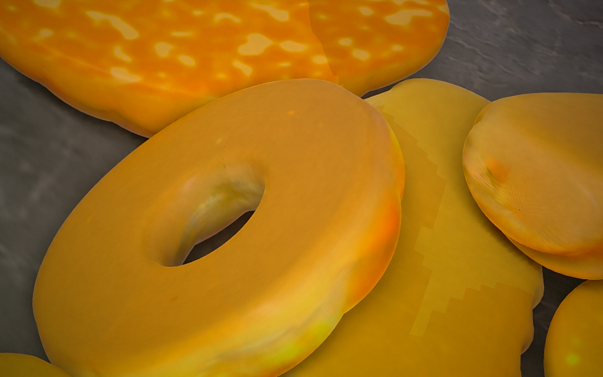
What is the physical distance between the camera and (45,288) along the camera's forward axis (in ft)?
1.771

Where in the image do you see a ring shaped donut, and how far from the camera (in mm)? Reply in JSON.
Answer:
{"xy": [310, 165], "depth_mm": 519}

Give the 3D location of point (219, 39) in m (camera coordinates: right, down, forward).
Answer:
(-0.022, -0.041, 0.582)

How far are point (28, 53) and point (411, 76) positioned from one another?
4.88 inches

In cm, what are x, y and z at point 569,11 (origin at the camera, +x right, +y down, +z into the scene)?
(8.4, -5.6, 67.0)

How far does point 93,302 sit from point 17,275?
0.048m

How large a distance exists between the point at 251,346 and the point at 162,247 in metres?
0.060

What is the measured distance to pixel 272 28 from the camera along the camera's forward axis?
587 millimetres

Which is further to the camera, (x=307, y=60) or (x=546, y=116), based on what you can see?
(x=307, y=60)

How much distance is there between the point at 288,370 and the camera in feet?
1.659

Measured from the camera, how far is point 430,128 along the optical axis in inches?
22.57

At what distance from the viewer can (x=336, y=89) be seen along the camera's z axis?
0.541 m

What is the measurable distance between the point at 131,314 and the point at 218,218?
53 mm

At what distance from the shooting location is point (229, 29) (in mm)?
584

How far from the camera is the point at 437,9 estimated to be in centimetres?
59.9

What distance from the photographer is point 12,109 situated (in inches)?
23.79

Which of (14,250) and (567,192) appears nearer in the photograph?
(567,192)
